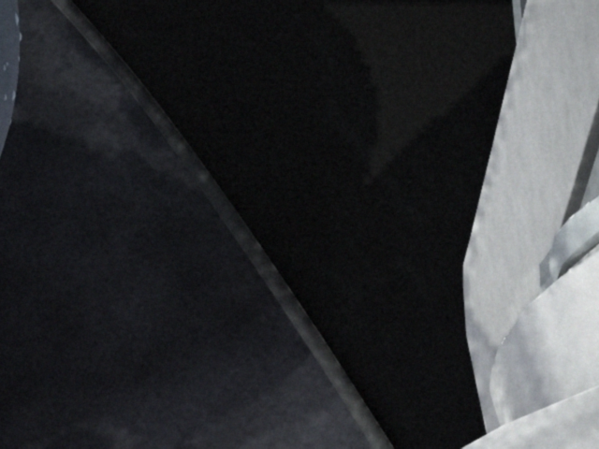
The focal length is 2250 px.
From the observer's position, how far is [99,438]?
0.541m

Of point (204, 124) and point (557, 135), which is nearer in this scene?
point (557, 135)

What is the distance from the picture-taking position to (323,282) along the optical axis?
0.576 m

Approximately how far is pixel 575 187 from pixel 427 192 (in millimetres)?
195

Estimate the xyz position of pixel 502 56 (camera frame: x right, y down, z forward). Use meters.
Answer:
(0.056, -0.047, 0.624)

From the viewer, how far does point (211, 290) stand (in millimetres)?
568

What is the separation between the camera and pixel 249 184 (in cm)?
59.4

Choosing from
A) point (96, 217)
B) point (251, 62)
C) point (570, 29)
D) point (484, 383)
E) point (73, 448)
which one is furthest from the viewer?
point (251, 62)

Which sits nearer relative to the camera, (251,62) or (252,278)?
(252,278)

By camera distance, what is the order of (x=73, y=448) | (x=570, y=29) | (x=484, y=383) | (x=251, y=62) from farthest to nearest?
(x=251, y=62) → (x=73, y=448) → (x=484, y=383) → (x=570, y=29)

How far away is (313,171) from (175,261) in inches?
1.93

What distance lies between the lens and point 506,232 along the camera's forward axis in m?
0.446

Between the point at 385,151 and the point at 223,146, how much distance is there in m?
0.043

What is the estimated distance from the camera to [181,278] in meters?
0.570

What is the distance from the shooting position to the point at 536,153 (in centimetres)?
41.9

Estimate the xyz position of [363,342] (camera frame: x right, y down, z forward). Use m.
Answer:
(0.016, 0.030, 0.566)

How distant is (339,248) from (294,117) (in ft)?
0.148

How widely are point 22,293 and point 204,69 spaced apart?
0.295ft

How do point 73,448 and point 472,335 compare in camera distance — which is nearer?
point 472,335

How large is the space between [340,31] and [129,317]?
0.376ft

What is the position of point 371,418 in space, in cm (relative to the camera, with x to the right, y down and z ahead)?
(1.7, 4.7, 54.6)

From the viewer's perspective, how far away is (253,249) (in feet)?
1.885

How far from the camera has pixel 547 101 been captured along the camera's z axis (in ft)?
1.337
